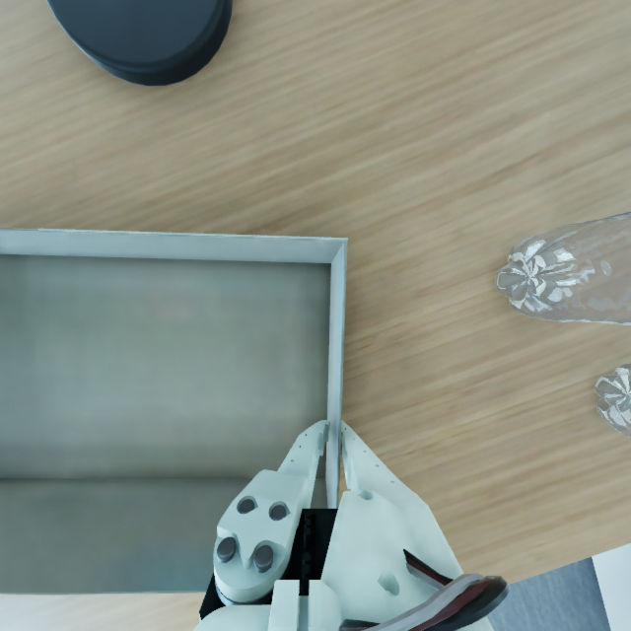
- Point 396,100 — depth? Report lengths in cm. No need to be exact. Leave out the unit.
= 15
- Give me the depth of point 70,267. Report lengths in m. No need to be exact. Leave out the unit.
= 0.16
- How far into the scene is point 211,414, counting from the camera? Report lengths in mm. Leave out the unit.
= 170
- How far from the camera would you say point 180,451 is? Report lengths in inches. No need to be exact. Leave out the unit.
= 7
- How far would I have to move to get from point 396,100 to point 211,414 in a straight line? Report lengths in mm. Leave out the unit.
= 283
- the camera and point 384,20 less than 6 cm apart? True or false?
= False.
